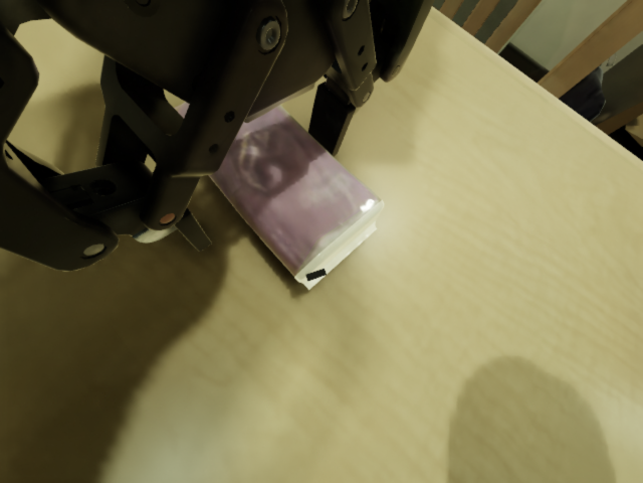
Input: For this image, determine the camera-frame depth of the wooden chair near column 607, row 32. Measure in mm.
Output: approx. 278 mm
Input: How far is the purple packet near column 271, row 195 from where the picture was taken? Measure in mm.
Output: approx. 112 mm
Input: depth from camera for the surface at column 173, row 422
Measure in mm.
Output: approx. 95 mm
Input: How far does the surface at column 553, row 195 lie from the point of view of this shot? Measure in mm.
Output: approx. 181 mm
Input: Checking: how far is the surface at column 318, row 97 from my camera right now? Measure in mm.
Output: approx. 120 mm
